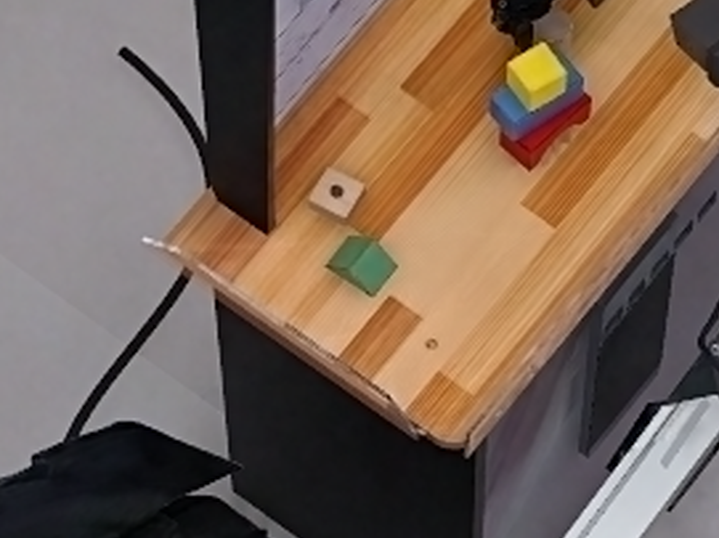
Let me know the depth of the blue block located at (518, 123). Use meters. Reply in plain English.
It's 3.11 m away.

Work out how far the green wedge block located at (359, 266) is from the camera's viewpoint. Use meters. Reply in plain English.
Its depth is about 3.11 m.

What's the distance from my viewpoint to point (523, 33)? Use meters. Reply in plain English.
It's 3.12 m away.

I'd like the distance from the camera to point (425, 226). Use meters. Reply in plain English.
Roughly 3.14 m.

Work out which of point (131, 170) and point (396, 43) is closer to the camera. Reply in plain English.
Looks like point (396, 43).

Give me the depth of point (62, 261). Use meters. Reply in plain English.
Its depth is about 3.73 m.

